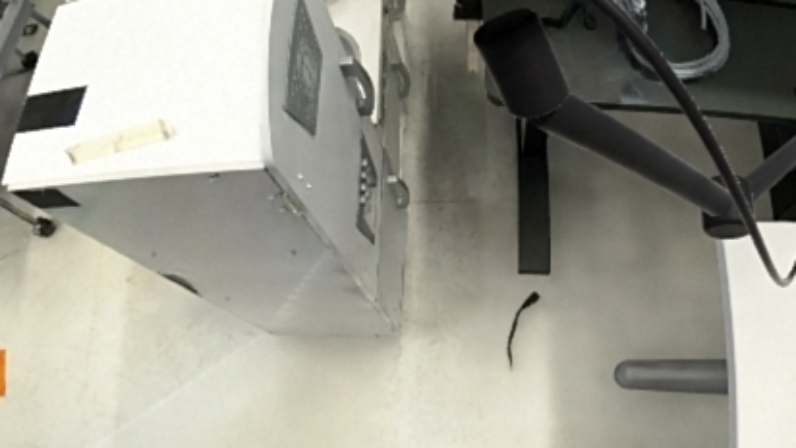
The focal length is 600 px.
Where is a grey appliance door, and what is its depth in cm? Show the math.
Pixel: (389, 275)
Edge pixels: (386, 322), (395, 175)
Size in pixels = sqrt((395 - 386)**2 + (322 - 175)**2) = 147 px
Actual size ~ 25.1 cm
Distance from the camera = focal length * actual size / size in pixels = 600 * 25.1 / 147 = 102.4 cm
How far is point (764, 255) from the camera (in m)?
0.184
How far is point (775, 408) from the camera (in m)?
0.401
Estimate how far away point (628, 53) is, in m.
0.549
